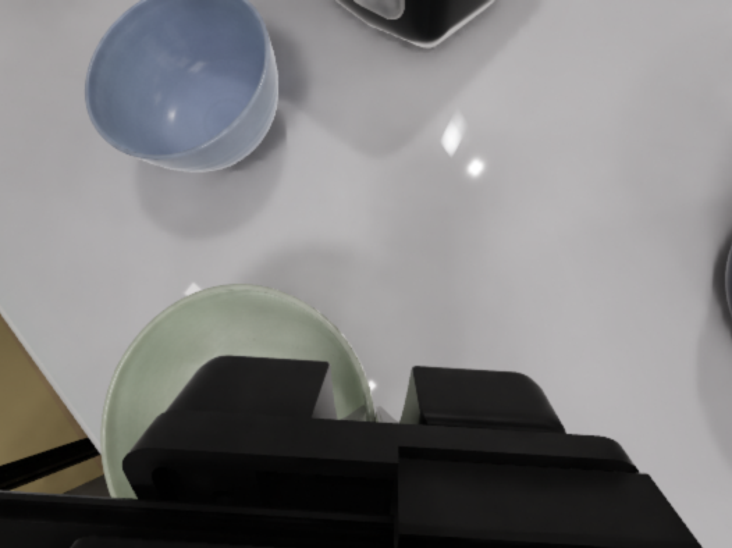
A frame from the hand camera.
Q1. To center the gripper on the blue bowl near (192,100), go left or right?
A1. Hmm, left.

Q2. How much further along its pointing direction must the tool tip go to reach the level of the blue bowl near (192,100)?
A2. 18.9 centimetres ahead.

